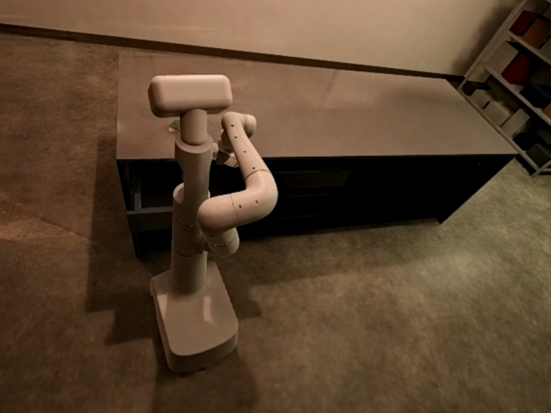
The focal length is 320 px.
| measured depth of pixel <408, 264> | 2.48 m |
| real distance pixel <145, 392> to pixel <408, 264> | 1.97 m |
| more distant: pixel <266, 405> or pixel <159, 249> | Pixel <159, 249> |
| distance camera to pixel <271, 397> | 1.70 m |
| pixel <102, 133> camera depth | 2.58 m |
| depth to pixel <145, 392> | 1.58 m |
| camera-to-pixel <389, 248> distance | 2.54 m |
